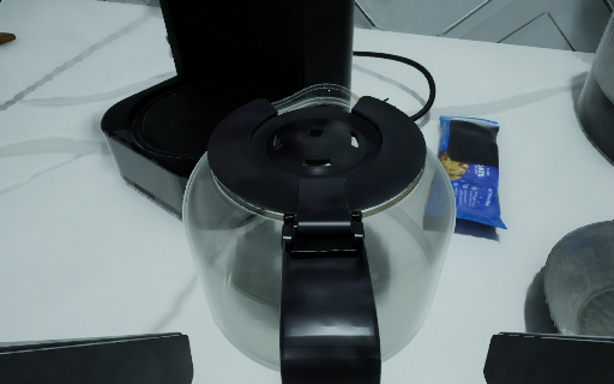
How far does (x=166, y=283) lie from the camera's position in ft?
0.809

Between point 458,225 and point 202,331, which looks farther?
point 458,225

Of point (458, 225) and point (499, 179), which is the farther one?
point (499, 179)

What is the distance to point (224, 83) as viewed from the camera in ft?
1.147

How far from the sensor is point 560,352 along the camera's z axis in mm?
64

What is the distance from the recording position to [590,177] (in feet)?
1.022

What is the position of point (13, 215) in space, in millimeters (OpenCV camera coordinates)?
(-206, 16, 295)

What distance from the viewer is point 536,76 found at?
0.439 metres

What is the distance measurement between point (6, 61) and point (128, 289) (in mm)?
421

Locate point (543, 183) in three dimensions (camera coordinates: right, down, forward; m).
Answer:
(0.174, -0.007, 0.308)

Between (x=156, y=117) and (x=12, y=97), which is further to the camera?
(x=12, y=97)

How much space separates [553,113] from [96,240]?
39.1cm

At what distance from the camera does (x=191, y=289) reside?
243 millimetres

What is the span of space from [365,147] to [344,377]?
0.327ft

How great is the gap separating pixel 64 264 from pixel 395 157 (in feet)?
0.706

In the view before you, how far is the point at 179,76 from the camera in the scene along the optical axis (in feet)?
1.157

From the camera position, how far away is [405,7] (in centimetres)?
52.1
